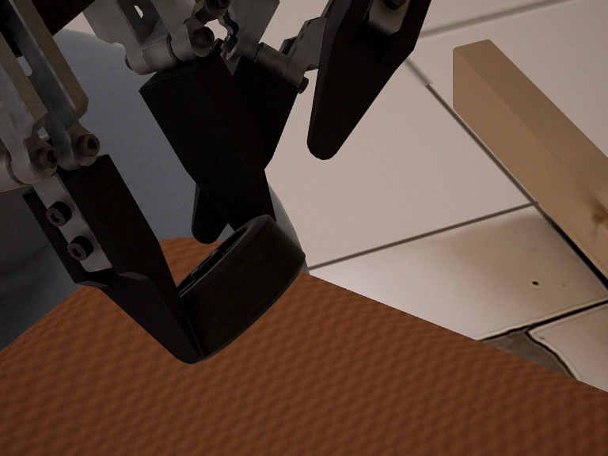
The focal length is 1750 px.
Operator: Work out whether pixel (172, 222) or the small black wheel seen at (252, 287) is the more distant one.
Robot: pixel (172, 222)
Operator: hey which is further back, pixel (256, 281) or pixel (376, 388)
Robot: pixel (376, 388)
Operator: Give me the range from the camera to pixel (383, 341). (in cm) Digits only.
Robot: 70.0
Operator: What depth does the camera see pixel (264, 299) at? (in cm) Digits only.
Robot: 43.4
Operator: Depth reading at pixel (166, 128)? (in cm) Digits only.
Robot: 46.0
